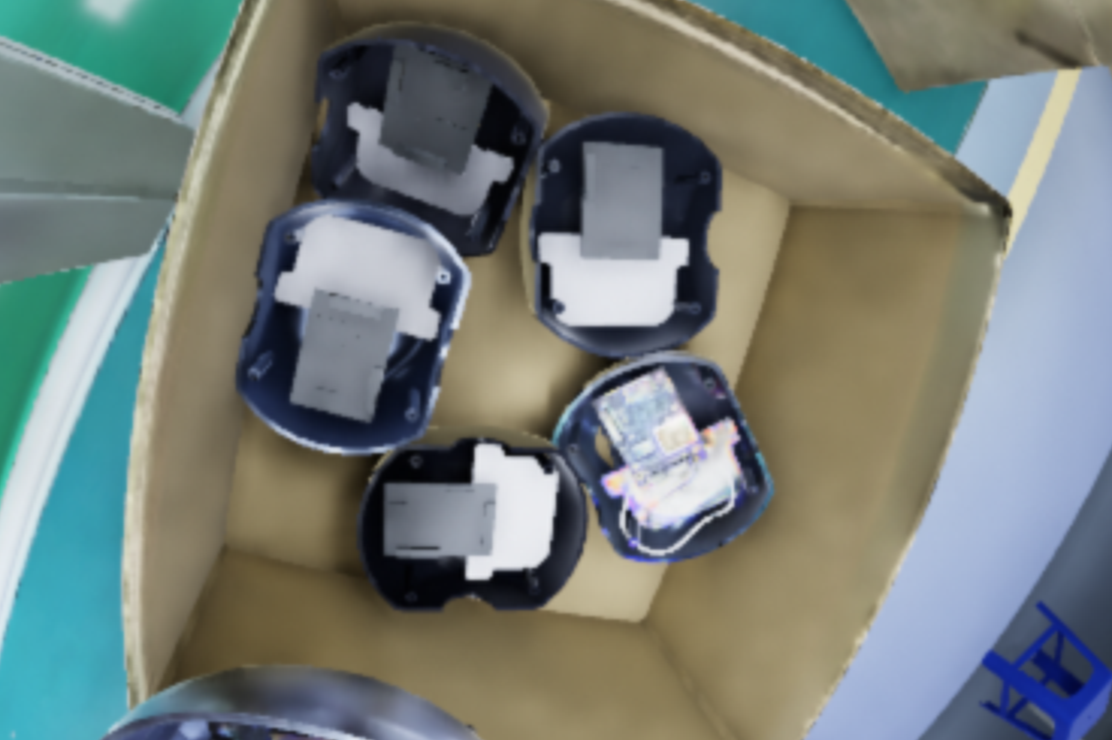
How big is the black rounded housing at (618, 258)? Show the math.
Actual size ~ 11.2 cm
Opposite edges: (615, 356), (624, 112)
Size in pixels = sqrt((624 - 615)**2 + (356 - 112)**2) = 244 px
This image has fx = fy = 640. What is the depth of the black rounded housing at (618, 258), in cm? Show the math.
Distance from the camera = focal length * actual size / size in pixels = 640 * 11.2 / 244 = 29.4 cm
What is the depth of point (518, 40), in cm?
21.7
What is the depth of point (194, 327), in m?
0.184
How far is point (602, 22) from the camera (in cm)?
17.8
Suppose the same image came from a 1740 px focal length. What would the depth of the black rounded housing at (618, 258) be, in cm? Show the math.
Distance from the camera = focal length * actual size / size in pixels = 1740 * 11.2 / 244 = 79.9 cm
